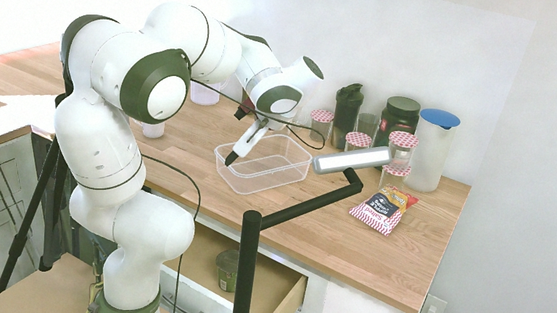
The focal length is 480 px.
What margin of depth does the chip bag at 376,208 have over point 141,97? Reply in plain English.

About 0.72 m.

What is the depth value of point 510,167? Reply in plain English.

That's 1.51 m.

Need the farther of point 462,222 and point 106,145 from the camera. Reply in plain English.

Point 462,222.

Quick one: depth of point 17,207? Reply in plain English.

Roughly 1.68 m from the viewpoint.

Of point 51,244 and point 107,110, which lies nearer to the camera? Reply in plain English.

Point 107,110 sits closer.

